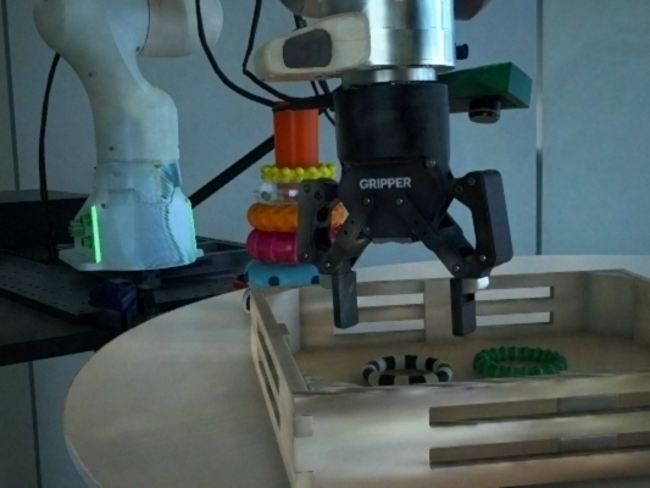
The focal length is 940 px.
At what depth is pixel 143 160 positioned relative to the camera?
122.1 centimetres

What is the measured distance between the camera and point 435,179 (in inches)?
23.35

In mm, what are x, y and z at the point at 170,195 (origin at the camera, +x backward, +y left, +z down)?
(-1247, 206, -64)

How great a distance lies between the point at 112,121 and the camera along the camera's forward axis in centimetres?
121.4

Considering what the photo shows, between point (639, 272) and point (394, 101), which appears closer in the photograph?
point (394, 101)

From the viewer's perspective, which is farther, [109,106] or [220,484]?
[109,106]

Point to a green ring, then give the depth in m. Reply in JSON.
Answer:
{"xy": [550, 365], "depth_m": 0.624}

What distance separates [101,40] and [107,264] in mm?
287

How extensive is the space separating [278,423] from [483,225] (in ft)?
0.57

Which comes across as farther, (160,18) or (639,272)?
(160,18)

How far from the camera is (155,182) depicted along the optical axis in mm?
1230

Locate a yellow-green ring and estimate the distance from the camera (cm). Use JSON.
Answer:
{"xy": [279, 173], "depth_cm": 81.4}

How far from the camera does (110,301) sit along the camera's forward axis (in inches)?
41.46

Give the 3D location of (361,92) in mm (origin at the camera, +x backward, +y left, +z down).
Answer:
(-586, -23, -95)

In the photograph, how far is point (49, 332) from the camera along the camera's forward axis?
104.2cm

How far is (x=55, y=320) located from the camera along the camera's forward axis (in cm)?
110.8

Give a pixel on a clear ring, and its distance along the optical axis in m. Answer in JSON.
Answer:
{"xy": [287, 197], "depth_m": 0.804}

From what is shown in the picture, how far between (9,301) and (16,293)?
0.02m

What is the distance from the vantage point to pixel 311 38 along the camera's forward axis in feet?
1.88

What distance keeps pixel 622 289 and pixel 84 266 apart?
2.439ft
